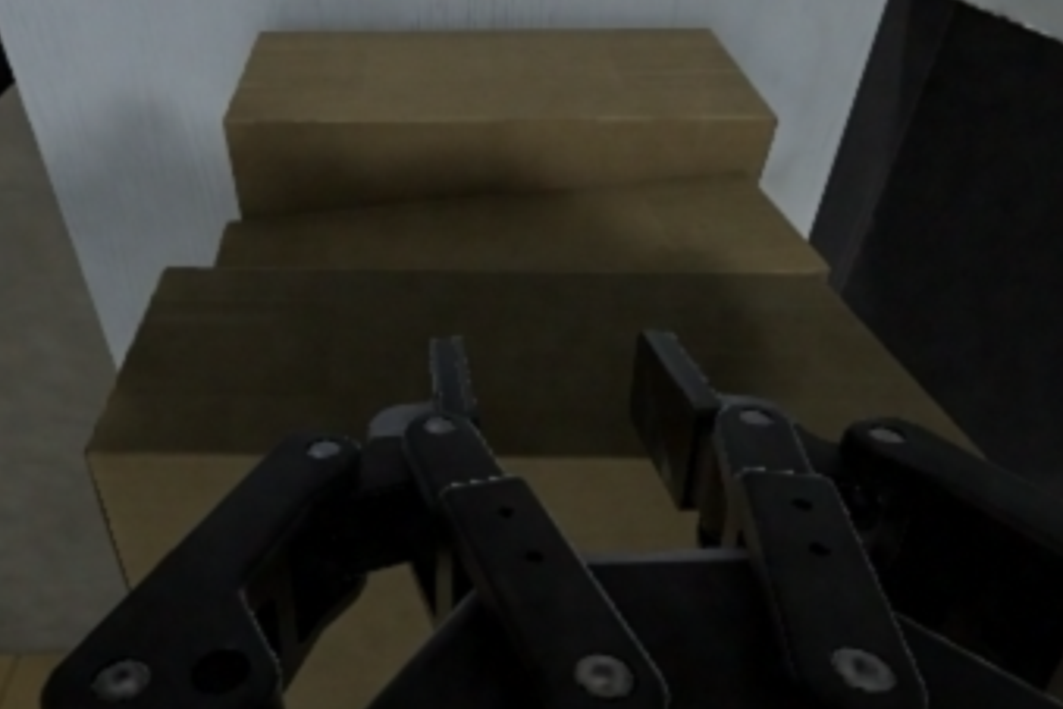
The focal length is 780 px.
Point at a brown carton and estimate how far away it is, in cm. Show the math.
Position in the image: (440, 101)
Edge pixels: (223, 128), (755, 91)
Apparent span = √((755 - 223)² + (128 - 91)²) = 533 px
Physical span ≈ 21.8 cm
Depth = focal length · physical span / apparent span = 780 · 21.8 / 533 = 31.9 cm
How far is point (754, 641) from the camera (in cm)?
8.8
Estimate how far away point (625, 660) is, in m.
0.077
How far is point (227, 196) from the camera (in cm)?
44.5
